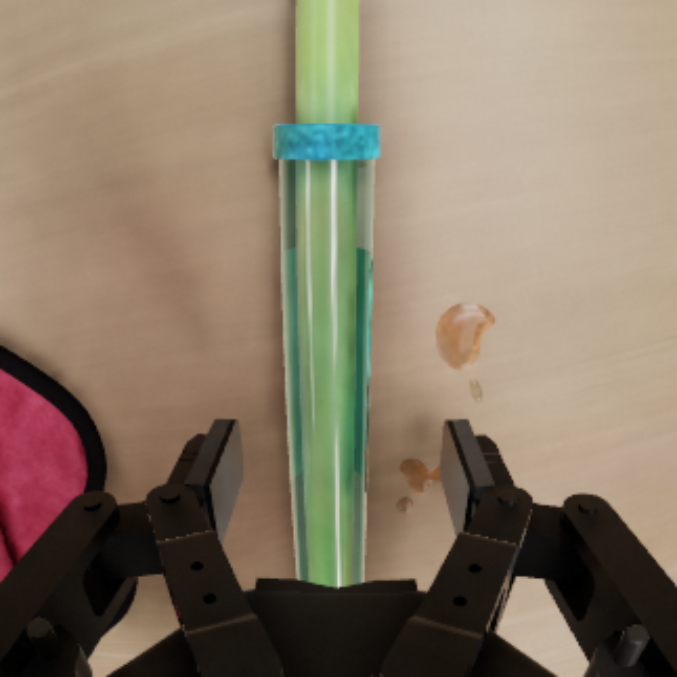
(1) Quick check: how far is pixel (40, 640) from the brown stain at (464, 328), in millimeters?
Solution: 154
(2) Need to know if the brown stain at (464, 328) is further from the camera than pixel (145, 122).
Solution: Yes
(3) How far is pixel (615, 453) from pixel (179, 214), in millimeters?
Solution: 193
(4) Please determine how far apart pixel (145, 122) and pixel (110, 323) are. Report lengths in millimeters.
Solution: 72
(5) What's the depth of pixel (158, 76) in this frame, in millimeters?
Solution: 154
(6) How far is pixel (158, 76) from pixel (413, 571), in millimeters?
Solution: 220
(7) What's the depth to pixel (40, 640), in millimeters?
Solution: 79
